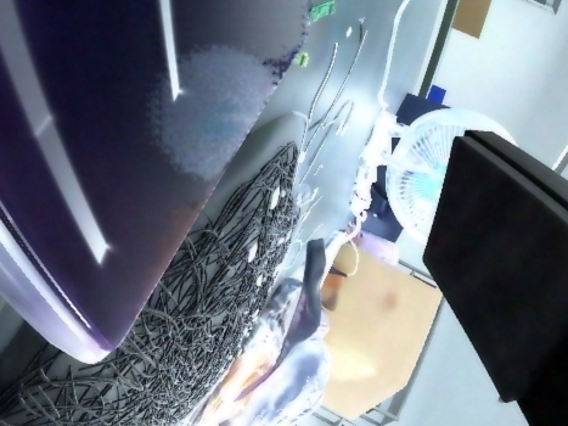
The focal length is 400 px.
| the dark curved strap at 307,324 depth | 48.9 centimeters |
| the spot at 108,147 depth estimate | 5.2 centimeters |
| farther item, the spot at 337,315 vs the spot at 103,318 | the spot at 337,315 |
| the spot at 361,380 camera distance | 82.5 centimeters |
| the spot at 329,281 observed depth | 81.8 centimeters |
